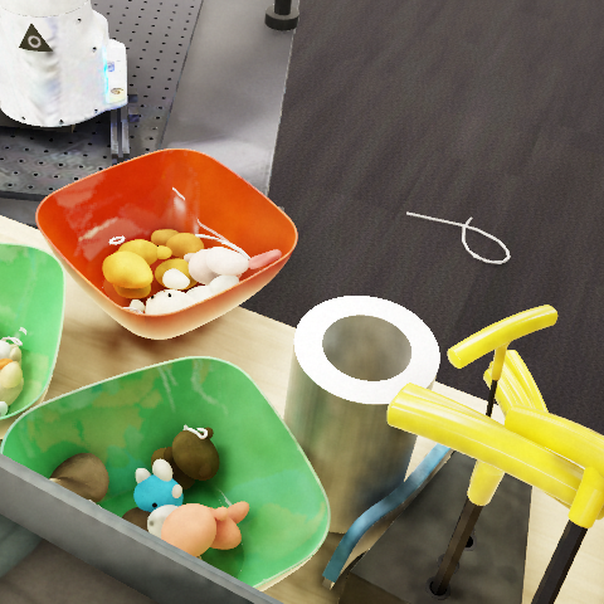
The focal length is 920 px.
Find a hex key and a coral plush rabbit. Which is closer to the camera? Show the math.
Hex key: pixel (595, 488), depth ≈ 47.7 cm
Coral plush rabbit: pixel (180, 526), depth ≈ 62.7 cm
Depths: 47.7 < 62.7
Closer: hex key
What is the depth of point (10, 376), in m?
0.736
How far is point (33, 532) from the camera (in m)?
0.384
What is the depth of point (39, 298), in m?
0.789
